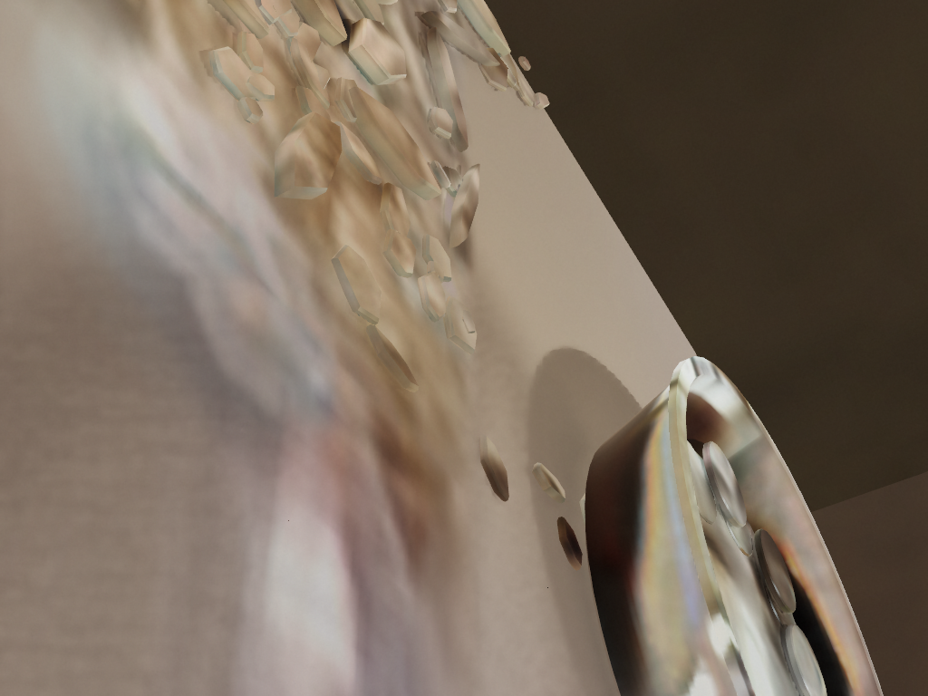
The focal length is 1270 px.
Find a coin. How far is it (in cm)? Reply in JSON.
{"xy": [777, 577], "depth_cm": 35.7}
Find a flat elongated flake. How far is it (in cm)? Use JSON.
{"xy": [409, 164], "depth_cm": 27.5}
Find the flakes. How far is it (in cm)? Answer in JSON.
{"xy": [478, 51], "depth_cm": 36.3}
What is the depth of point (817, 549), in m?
0.38
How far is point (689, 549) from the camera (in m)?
0.26
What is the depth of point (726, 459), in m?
0.36
